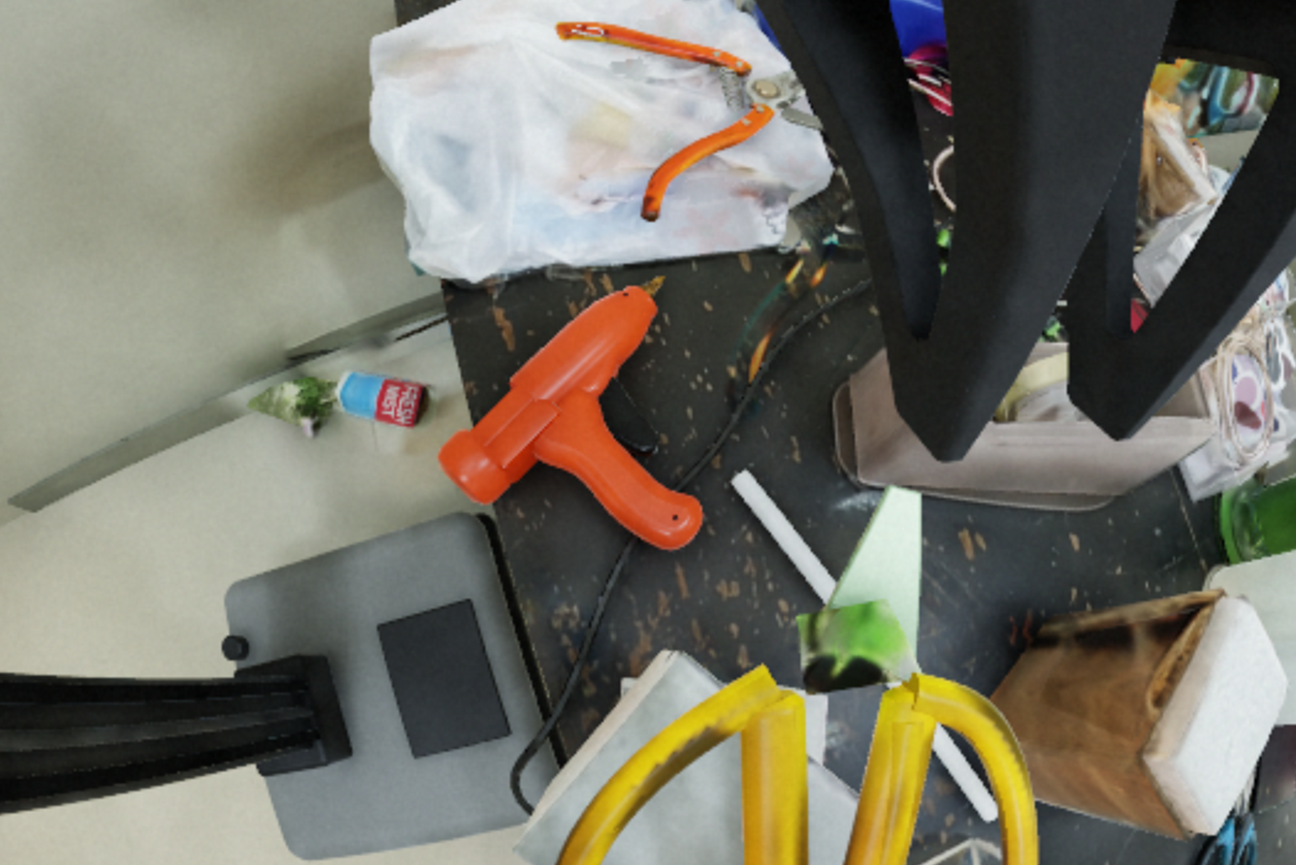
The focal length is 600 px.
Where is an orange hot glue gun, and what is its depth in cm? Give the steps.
Position in the image: (587, 405)
Endpoints: (441, 449), (645, 416)
Size in the image = √((645 - 441)² + (449 - 416)²) = 207 px
True size ≈ 10.1 cm
Depth = focal length · true size / size in the image = 600 · 10.1 / 207 = 29.3 cm
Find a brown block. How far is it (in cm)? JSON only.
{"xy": [1127, 740], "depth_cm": 15.5}
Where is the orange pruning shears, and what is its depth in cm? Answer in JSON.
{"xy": [769, 87], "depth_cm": 34.7}
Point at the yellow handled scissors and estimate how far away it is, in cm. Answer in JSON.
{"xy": [851, 637], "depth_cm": 9.9}
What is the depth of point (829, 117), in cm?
6.5
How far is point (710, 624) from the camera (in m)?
0.29
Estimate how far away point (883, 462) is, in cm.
27.8
